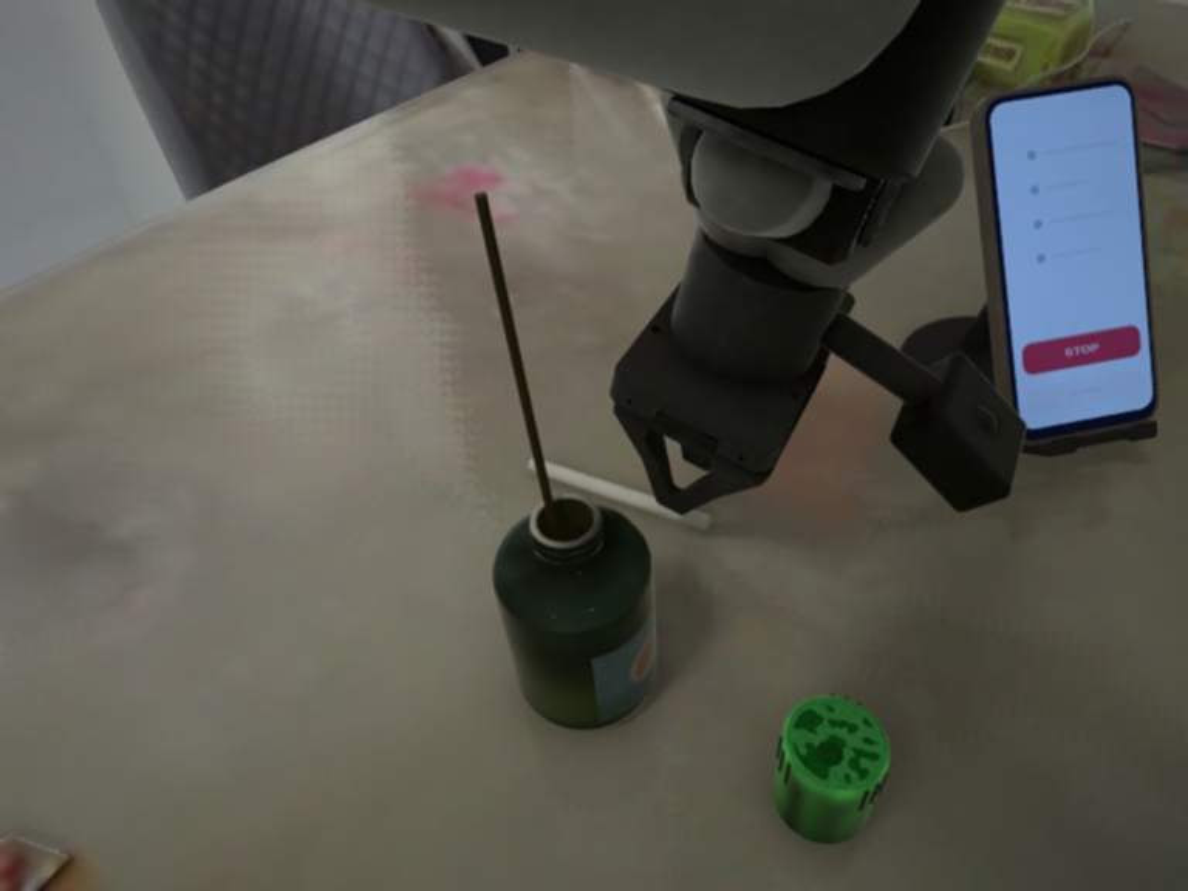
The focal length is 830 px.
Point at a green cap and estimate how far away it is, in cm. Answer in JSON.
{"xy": [834, 792], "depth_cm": 27.9}
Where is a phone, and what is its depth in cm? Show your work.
Position in the image: (1052, 345)
Opposite edges: (1050, 83), (1086, 435)
Span in the image = sqrt((1086 - 1050)^2 + (435 - 83)^2) = 354 px
Real span ≈ 16.8 cm
Depth = focal length * real span / span in the image = 830 * 16.8 / 354 = 39.4 cm
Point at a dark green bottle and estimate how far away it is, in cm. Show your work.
Position in the image: (604, 576)
Opposite edges: (501, 618), (654, 605)
Span in the image = sqrt((654 - 501)^2 + (618 - 605)^2) = 154 px
Real span ≈ 5.7 cm
Depth = focal length * real span / span in the image = 830 * 5.7 / 154 = 30.7 cm
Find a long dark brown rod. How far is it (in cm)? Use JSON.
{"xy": [503, 303], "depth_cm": 24.7}
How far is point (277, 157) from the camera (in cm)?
115.8
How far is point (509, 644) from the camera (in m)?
0.324
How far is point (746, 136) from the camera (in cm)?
16.1
